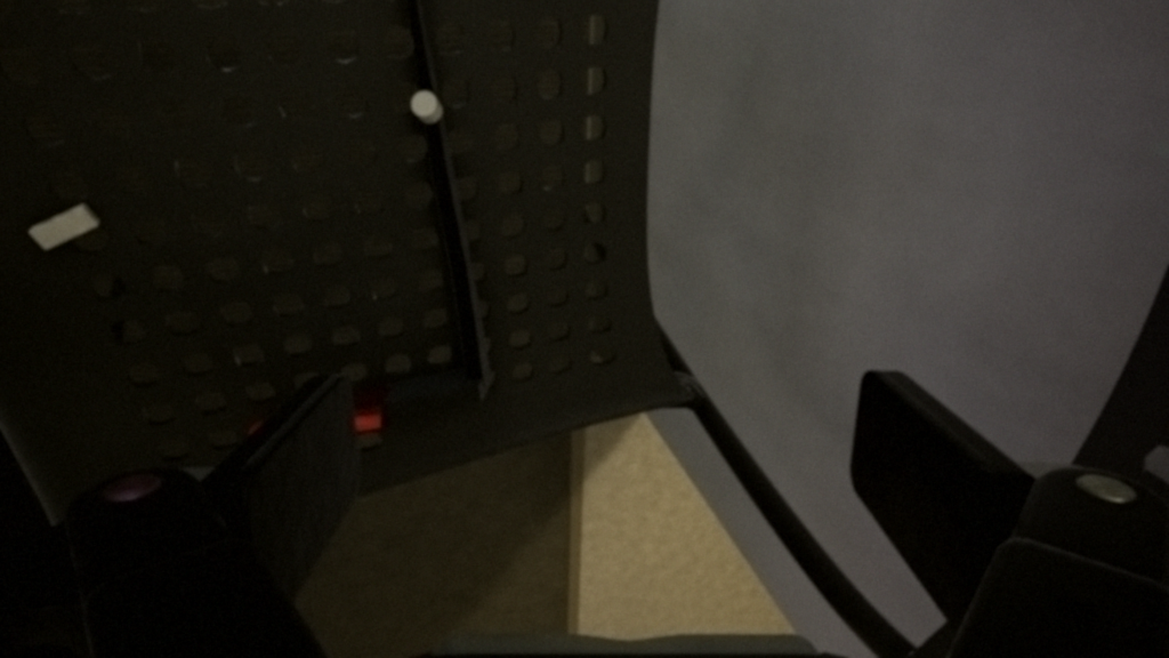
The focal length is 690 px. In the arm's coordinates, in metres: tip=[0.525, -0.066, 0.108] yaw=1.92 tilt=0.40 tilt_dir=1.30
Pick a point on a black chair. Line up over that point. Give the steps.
Black chair: at (46, 366)
Spot straight below the gripper: (437, 130)
Gap right in the picture ~ -0.176 m
Gap up in the picture ~ -0.087 m
Picture right, in the arm's axes = (cos(yaw), sin(yaw)) = (cos(1.92), sin(1.92)) = (-0.342, 0.940)
Picture up, in the arm's axes = (-sin(yaw), cos(yaw)) = (-0.940, -0.342)
Move = gap right * picture right + gap up * picture up = -0.176 * (-0.342, 0.940) + (-0.087) * (-0.940, -0.342) = (0.142, -0.136) m
New position = tip + move = (0.525, -0.066) + (0.142, -0.136) = (0.667, -0.202) m
Length of the move = sqrt(0.142**2 + (-0.136)**2) = 0.197 m
Lined up before the move (within 0.02 m)? 0.197 >= 0.02, so no
